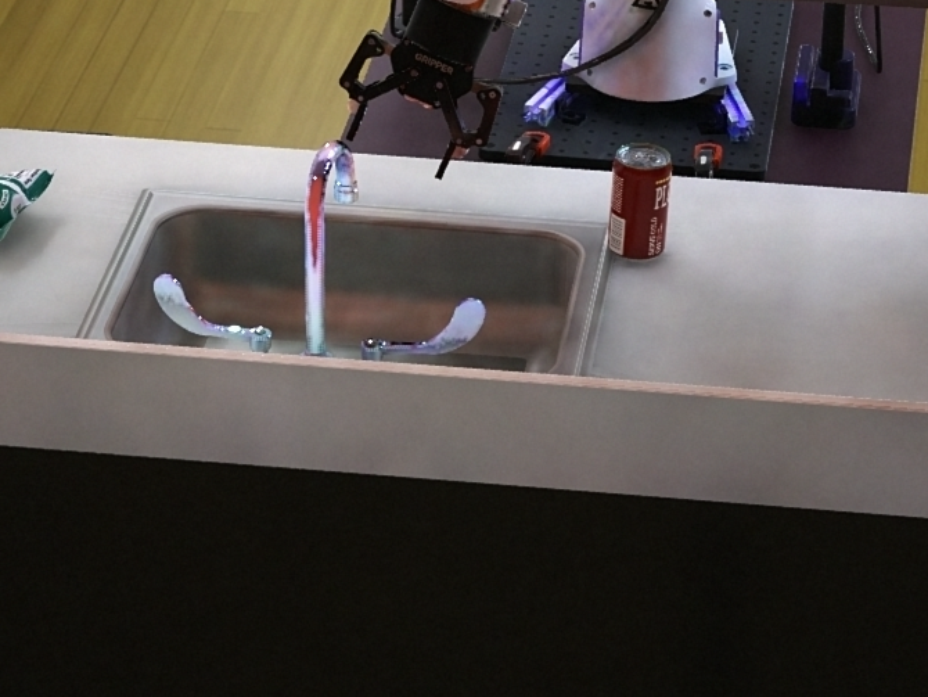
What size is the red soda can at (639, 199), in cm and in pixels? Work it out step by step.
Physical span ≈ 11.6 cm
Edges: (634, 261), (644, 142)
Apparent span = √((644 - 634)² + (261 - 142)²) = 119 px
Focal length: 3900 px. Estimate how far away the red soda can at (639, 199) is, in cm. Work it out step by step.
Distance = focal length · physical span / apparent span = 3900 · 11.6 / 119 = 380.2 cm
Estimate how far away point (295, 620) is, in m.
3.52
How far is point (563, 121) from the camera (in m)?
4.15
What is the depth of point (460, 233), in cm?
385.1
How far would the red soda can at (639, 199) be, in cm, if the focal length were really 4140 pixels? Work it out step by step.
Distance = focal length · physical span / apparent span = 4140 · 11.6 / 119 = 403.6 cm
